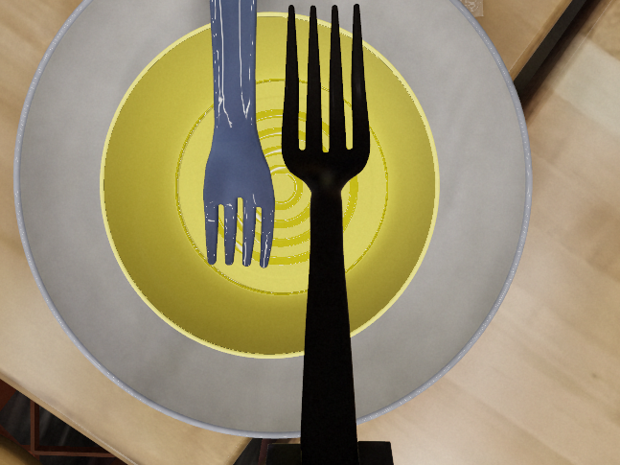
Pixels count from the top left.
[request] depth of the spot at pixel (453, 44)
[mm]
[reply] It's about 262 millimeters away.
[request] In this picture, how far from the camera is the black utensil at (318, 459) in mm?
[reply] The depth is 160 millimeters.
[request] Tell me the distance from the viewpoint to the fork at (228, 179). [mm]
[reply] I'd estimate 290 millimeters.
